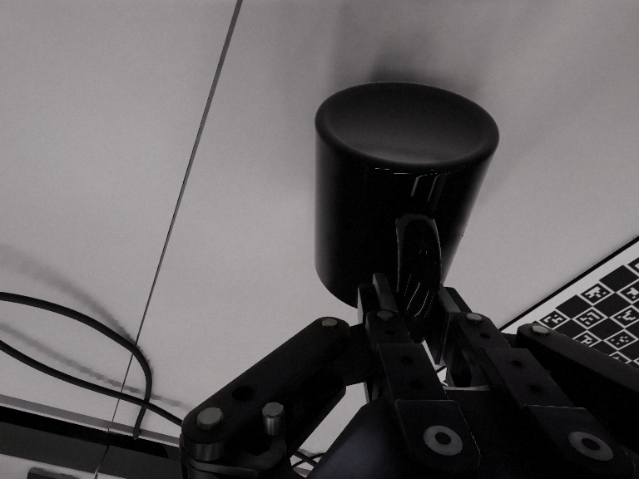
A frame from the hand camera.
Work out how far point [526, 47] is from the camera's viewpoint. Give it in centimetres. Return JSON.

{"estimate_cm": 20.5}

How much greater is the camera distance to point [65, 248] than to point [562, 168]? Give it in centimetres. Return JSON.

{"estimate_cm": 6.2}

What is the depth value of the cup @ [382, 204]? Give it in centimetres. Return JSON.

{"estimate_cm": 15.4}

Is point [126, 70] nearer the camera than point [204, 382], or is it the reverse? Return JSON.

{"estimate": "point [126, 70]"}

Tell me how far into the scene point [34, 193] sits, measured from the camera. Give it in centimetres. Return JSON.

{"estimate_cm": 27.7}

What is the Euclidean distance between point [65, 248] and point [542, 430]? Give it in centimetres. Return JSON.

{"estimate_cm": 34.8}

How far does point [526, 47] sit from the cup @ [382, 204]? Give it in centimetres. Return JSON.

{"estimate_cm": 13.6}

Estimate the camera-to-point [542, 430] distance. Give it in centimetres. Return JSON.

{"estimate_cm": 7.0}

